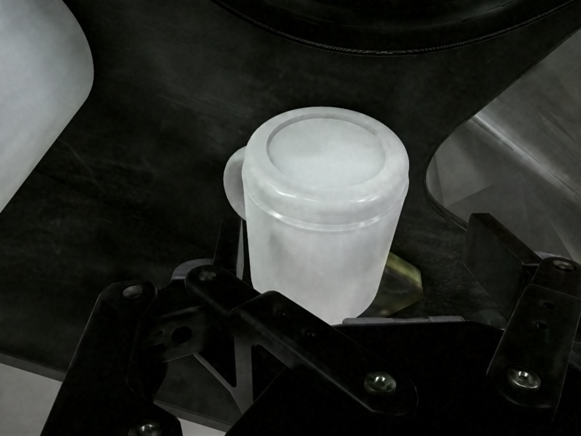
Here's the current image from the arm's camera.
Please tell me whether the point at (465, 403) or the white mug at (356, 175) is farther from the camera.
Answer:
The white mug at (356, 175) sits farther back.
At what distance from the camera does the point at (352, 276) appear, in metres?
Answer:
Somewhere near 0.180 metres.
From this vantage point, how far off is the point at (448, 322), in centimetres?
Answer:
The point at (448, 322) sits about 9.9 centimetres away.
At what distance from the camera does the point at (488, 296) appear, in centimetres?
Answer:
29.2 centimetres or so.
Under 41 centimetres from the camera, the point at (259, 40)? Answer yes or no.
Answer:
yes
